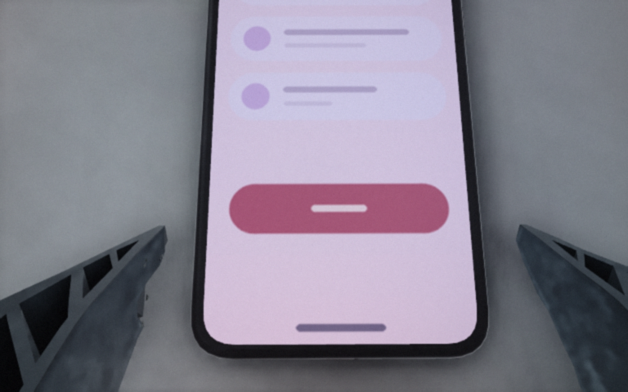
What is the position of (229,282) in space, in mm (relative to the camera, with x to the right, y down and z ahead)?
(-21, 21, 128)

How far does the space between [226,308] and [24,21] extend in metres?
0.111

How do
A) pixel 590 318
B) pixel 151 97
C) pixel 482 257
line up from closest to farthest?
pixel 590 318, pixel 482 257, pixel 151 97

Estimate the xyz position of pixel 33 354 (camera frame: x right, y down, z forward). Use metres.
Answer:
(-0.041, 0.023, 0.075)

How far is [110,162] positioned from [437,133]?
0.301 ft

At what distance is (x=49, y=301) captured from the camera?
0.091m

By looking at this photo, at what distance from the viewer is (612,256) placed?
0.463 ft

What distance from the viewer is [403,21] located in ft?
0.483

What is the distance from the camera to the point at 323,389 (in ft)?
0.434

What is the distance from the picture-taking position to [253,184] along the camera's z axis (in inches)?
5.30

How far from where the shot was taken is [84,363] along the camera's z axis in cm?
8.3

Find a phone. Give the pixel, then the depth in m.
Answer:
[316,149], 0.137 m

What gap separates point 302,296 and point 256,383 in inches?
1.06

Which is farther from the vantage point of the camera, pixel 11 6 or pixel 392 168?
pixel 11 6

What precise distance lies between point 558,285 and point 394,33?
3.17 inches

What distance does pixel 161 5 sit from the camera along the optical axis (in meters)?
0.161

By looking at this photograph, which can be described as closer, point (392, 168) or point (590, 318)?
point (590, 318)

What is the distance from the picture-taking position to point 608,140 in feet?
0.492
